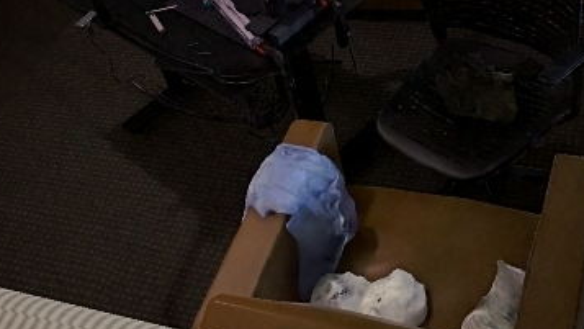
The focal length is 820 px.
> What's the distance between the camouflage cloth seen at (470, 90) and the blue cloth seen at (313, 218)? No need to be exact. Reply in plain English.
It comes to 0.7 metres.
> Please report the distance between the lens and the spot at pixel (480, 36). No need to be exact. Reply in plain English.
Depth: 3.2 metres.
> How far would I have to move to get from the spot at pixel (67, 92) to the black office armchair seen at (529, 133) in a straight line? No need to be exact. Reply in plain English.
2.1 metres
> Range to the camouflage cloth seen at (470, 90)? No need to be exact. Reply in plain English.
2.3 metres, roughly.
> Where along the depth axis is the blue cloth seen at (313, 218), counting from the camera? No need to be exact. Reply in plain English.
1.9 metres or so.
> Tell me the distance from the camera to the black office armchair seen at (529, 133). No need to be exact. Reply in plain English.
I'd say 2.2 metres.
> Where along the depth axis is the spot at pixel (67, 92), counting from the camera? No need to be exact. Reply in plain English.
Around 3.5 metres.
